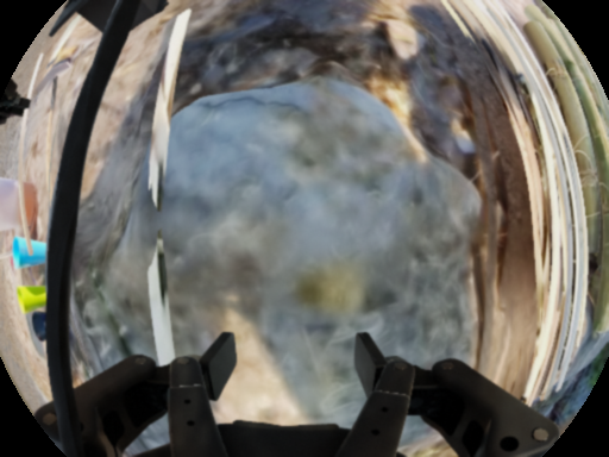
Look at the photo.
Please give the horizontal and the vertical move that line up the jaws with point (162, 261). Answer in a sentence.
Translate 14.4 cm to the left and 3.5 cm up.
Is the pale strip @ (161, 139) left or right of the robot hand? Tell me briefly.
Left.
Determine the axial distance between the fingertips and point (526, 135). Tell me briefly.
About 9.4 cm, forward only.
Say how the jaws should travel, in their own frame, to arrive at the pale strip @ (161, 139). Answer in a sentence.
The hand-frame displacement from the fingertips to the pale strip @ (161, 139) is 16.0 cm to the left, 17.2 cm up and 8.8 cm forward.
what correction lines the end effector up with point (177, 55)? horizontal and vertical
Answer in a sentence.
I'd say 17.8 cm to the left and 32.1 cm up.
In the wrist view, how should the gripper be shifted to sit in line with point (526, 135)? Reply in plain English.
Needs 36.7 cm to the right and 22.2 cm up to point at point (526, 135).
